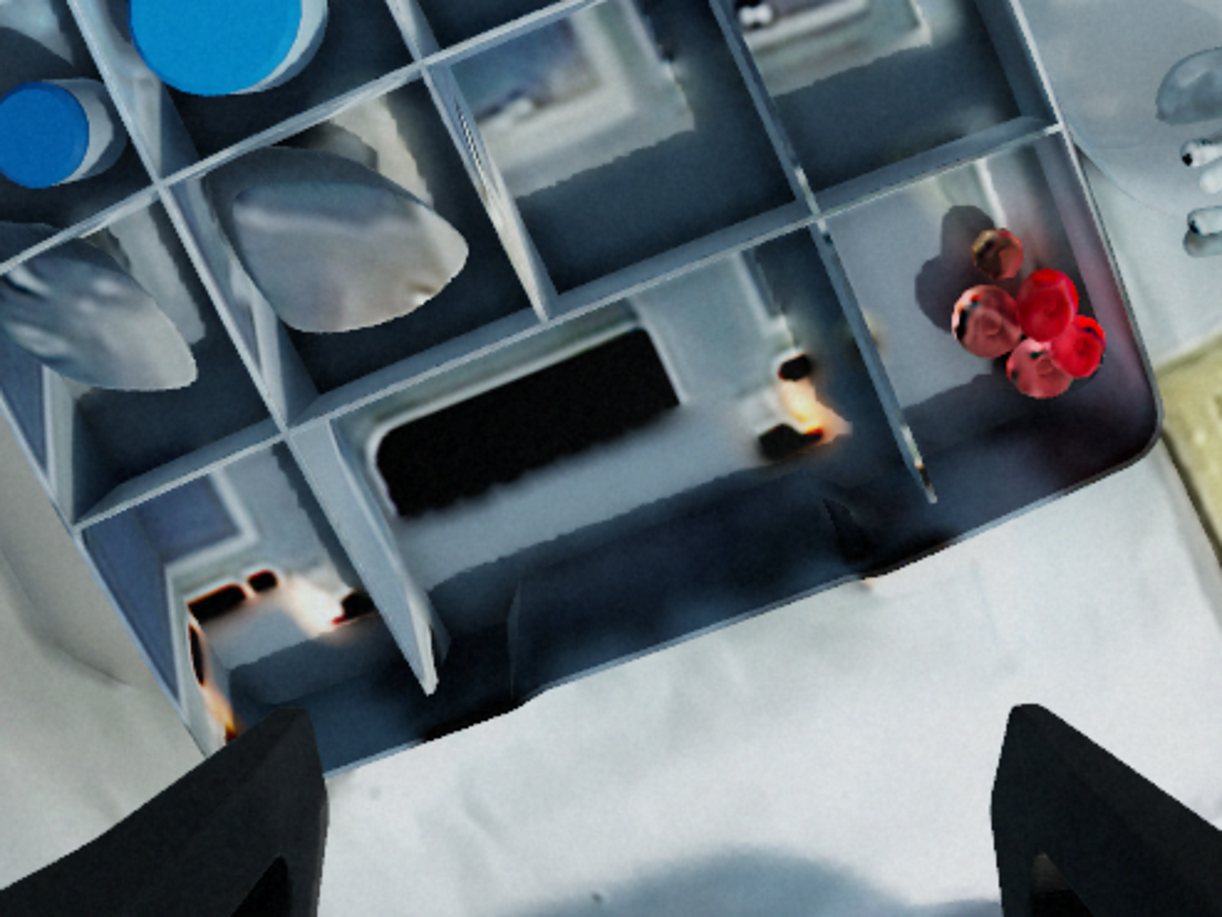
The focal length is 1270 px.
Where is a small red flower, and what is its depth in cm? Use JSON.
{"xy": [1047, 315], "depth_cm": 32.4}
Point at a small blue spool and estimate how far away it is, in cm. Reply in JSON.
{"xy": [26, 132], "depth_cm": 28.8}
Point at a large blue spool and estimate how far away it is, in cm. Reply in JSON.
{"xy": [216, 33], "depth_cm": 28.5}
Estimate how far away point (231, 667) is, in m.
0.36
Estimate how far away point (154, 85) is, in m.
0.31
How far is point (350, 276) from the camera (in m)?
0.30
